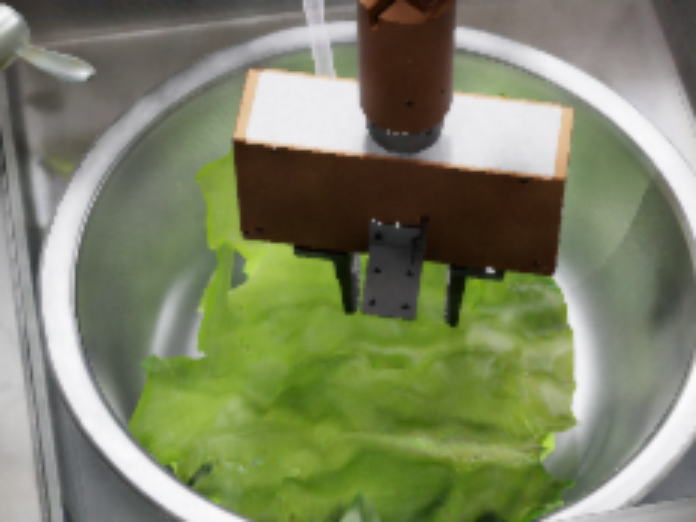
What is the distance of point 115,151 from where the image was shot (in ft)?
4.041

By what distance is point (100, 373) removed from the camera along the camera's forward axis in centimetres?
117.6

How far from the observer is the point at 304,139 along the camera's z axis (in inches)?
42.07

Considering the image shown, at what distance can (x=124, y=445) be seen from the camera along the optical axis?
112.2cm

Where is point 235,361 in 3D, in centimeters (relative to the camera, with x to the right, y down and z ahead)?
(-5.8, 5.2, 121.0)

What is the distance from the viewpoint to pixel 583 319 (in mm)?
1273

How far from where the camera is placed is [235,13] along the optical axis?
1402 millimetres

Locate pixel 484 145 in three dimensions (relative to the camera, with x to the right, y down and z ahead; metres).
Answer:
(0.063, -0.054, 1.065)

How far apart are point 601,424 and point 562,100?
0.599 ft

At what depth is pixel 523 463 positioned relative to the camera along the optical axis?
3.820 ft

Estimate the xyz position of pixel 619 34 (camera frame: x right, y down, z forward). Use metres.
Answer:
(0.167, -0.139, 1.400)

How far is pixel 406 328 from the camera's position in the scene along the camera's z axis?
1.220 m

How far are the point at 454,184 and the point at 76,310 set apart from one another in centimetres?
21.9

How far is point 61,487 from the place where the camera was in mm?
1199
